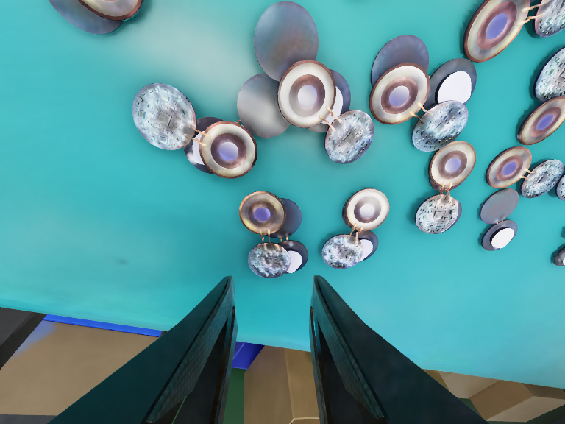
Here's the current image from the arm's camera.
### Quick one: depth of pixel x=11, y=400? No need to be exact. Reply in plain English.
I'd say 0.56 m.

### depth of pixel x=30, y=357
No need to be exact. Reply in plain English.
The camera is 0.64 m from pixel x=30, y=357.

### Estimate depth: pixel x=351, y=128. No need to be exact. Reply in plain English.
Looks like 0.10 m.

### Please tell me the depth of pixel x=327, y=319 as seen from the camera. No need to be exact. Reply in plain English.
It's about 0.07 m away.

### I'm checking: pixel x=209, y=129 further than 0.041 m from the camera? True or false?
True

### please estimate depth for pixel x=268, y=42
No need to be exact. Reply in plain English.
Looks like 0.08 m.

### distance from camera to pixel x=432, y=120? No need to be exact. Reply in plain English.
0.11 m or so.

